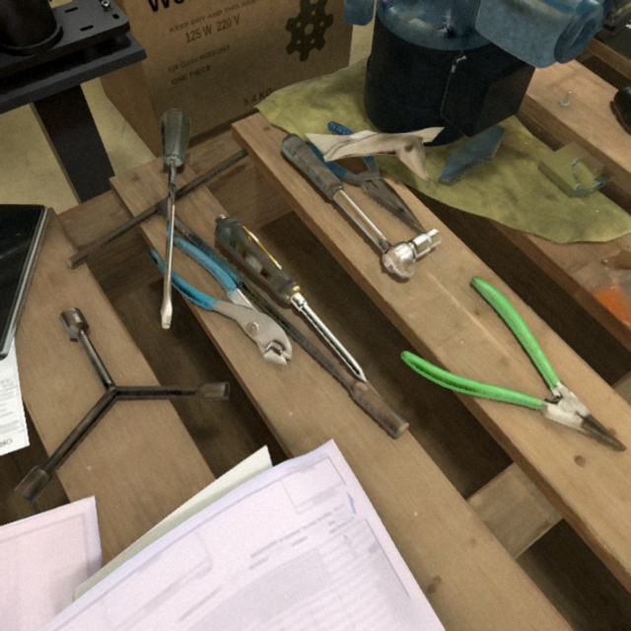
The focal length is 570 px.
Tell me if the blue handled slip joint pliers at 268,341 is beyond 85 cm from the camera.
No

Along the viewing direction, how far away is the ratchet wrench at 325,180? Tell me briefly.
Approximately 53.7 cm.

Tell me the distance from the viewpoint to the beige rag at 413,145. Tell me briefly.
About 53.3 cm from the camera.

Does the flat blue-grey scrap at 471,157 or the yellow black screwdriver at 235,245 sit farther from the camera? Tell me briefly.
The flat blue-grey scrap lies farther out.

